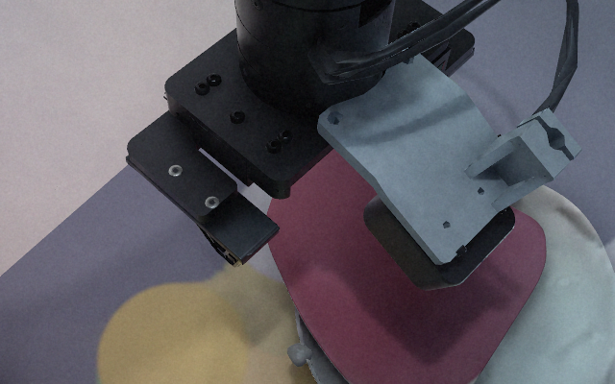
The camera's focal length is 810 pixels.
The scene depth at point x=513, y=195 is 0.29 m.
The scene depth at point x=480, y=64 is 0.46 m.
The scene depth at point x=154, y=165 is 0.32 m.
